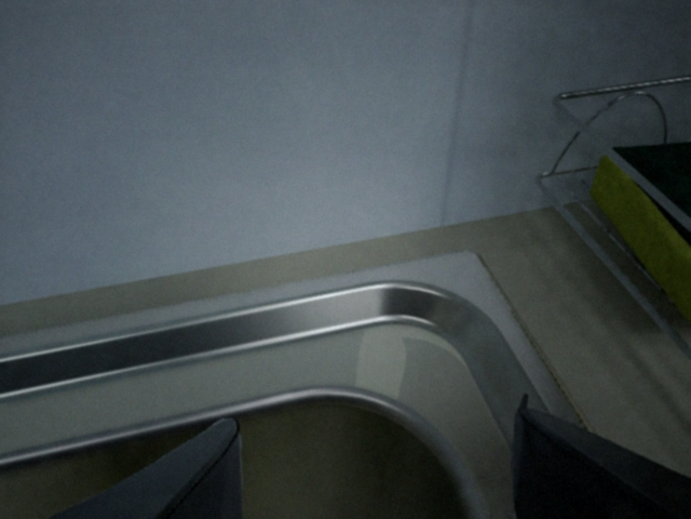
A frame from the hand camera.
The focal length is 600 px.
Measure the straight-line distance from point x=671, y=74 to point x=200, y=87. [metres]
Approximately 0.242 metres
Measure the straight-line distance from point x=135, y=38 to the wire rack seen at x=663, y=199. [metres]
Approximately 0.217 metres
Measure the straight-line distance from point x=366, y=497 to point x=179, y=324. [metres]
Approximately 0.141 metres
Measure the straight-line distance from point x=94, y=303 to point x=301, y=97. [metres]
Approximately 0.146 metres
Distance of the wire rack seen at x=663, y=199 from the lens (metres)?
Approximately 0.236 metres
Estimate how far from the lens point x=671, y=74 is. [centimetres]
Approximately 31.4 centimetres
